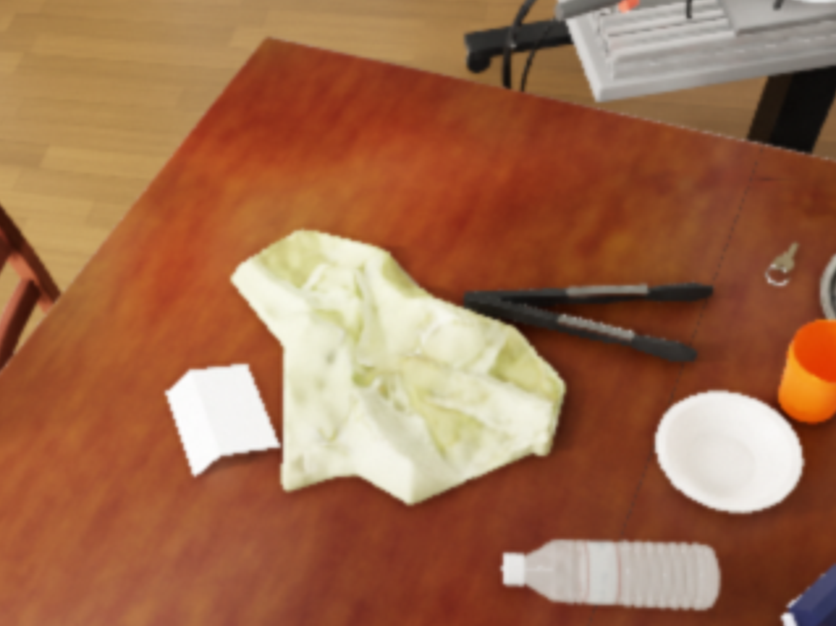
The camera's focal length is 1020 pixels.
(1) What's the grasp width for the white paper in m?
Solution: approximately 0.101 m
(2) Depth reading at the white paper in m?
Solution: approximately 1.153 m
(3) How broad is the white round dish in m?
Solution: approximately 0.139 m
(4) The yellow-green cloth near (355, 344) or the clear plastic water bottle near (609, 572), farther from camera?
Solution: the yellow-green cloth
